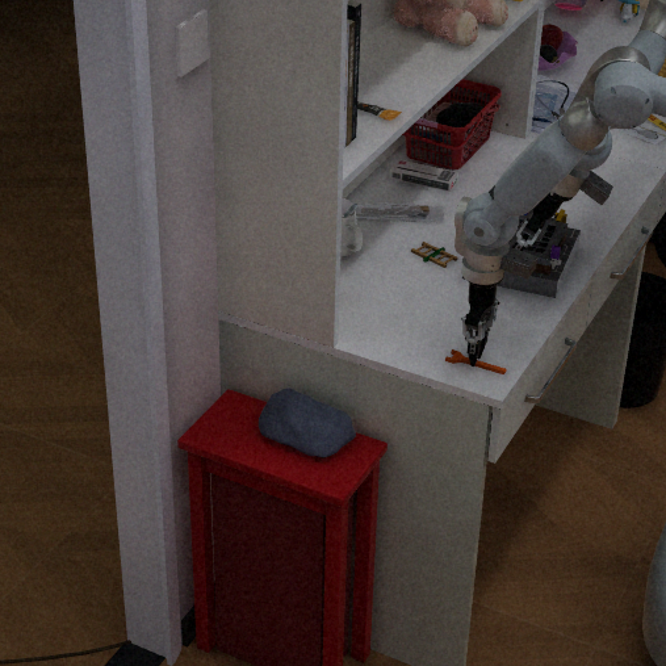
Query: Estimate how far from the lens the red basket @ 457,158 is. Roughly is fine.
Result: ~3.3m
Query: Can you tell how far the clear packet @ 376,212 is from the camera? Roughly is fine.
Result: ~3.1m
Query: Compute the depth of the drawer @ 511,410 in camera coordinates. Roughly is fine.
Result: ~2.7m
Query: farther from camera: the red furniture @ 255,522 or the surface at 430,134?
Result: the surface at 430,134
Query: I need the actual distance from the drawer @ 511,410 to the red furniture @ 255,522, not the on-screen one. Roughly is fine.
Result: ~0.5m
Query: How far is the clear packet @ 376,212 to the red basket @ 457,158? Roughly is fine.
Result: ~0.3m
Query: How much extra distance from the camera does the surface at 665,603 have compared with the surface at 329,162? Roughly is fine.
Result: ~0.4m
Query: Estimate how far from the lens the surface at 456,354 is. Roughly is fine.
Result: ~2.7m
